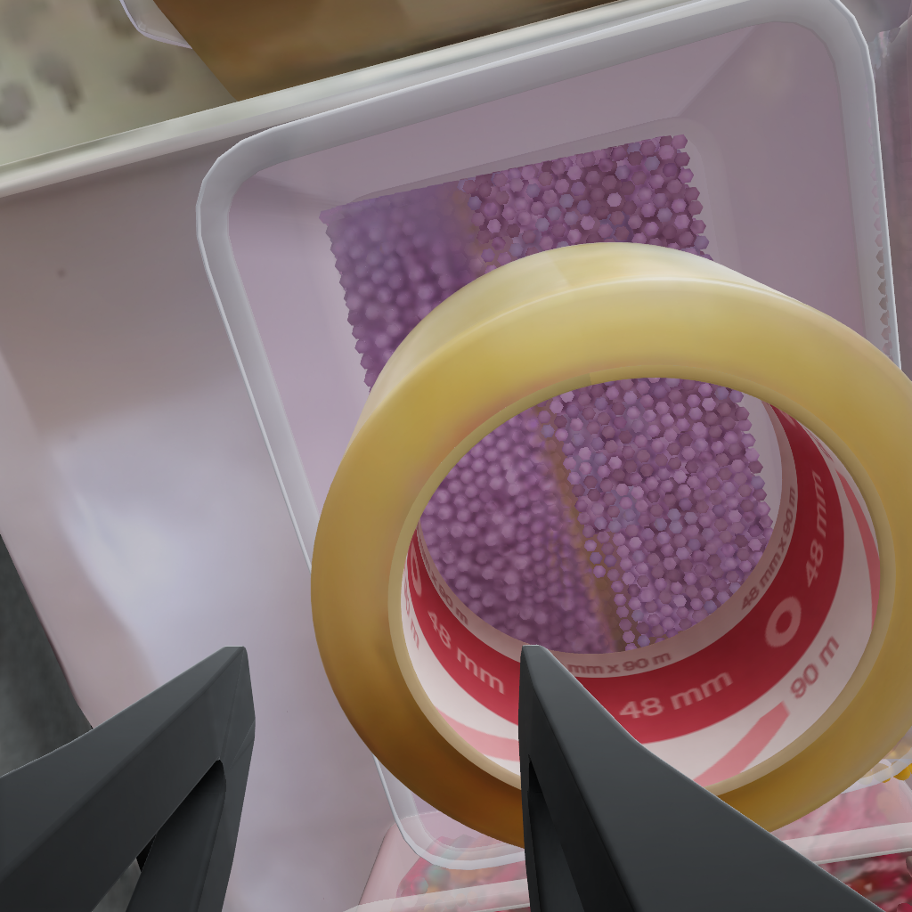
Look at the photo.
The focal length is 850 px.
Question: Please estimate how far the spot at (800, 717) lies ahead of the gripper tips along its pointing axis.
Answer: About 2.2 centimeters, forward only.

Question: quick one: wrist camera frame, up or down for the fingers to point at the spot at (85, 138)
Answer: Nudge it up.

Question: Looking at the image, how far left or right of the fingertips is the spot at (85, 138)?
Answer: 7.7 centimeters left to line up with the spot at (85, 138).

